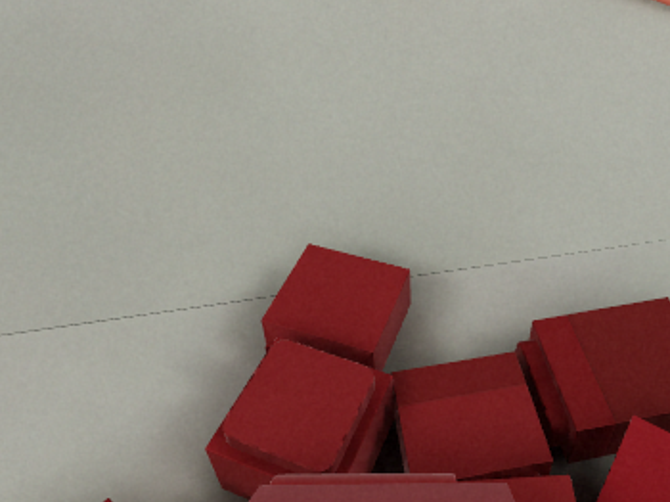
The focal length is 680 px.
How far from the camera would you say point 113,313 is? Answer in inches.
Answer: In this image, the depth of point 113,313 is roughly 8 in.
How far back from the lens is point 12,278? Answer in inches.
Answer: The distance between the camera and point 12,278 comes out to 9 in.
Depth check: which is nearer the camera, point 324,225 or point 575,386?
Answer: Weighing point 324,225 against point 575,386 for camera distance, the nearer is point 575,386.
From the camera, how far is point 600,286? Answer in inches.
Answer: Point 600,286 appears at a camera distance of 8 in.
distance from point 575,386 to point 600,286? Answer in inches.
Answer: Measured point to point, point 575,386 and point 600,286 are 2 in apart.
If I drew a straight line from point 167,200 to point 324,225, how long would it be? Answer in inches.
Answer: Going straight from point 167,200 to point 324,225 covers 2 in.
